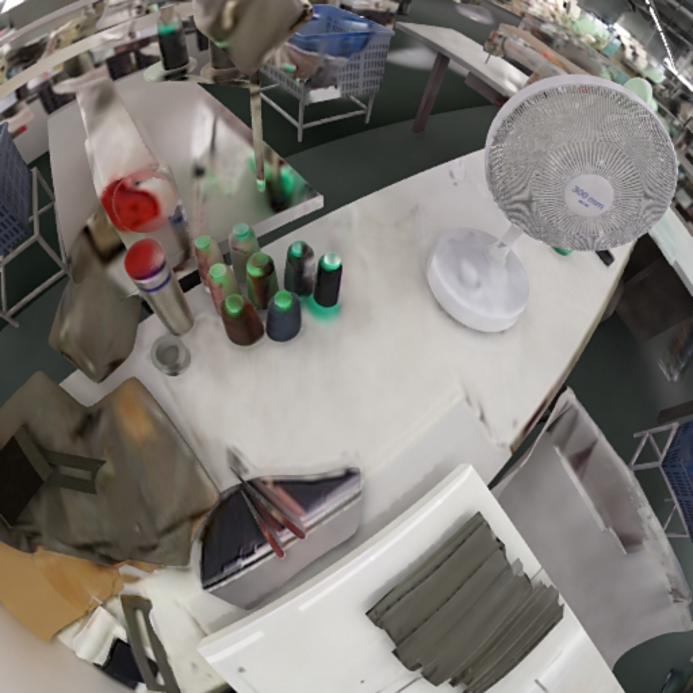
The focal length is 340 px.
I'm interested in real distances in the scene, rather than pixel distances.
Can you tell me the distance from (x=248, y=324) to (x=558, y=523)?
0.897m

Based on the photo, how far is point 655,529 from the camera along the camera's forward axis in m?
0.538

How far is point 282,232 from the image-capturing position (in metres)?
1.491

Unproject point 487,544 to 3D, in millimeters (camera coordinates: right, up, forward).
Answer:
(205, -287, 410)

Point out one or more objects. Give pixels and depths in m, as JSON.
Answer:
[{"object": "white desk fan", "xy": [477, 279], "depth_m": 0.627}]

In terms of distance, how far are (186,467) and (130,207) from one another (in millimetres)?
379

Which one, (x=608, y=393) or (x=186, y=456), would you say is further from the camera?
(x=608, y=393)

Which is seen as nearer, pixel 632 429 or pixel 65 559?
pixel 65 559

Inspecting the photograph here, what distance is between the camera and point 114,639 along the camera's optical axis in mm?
317

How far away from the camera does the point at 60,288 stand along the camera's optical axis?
1.211 metres

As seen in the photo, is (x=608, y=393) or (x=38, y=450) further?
(x=608, y=393)

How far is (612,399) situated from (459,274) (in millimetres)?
1544

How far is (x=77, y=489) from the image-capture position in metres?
0.375

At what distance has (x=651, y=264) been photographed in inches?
45.78

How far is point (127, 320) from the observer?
0.510 meters

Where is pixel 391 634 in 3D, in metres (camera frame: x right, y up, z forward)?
(0.062, -0.391, 0.348)

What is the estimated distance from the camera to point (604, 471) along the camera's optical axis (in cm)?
63.5

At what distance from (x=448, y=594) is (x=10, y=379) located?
179.4cm
